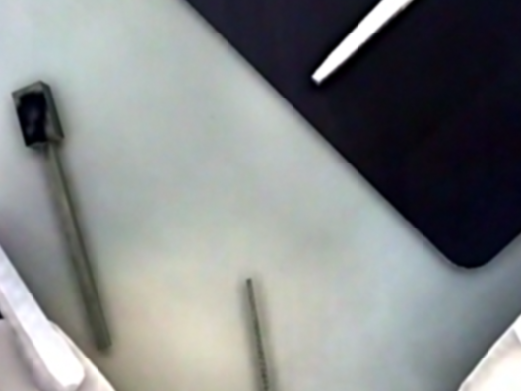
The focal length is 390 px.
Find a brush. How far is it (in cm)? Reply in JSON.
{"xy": [29, 108], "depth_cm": 23.9}
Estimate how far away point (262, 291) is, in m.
0.22
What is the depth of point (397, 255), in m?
0.21
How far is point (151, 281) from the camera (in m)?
0.23
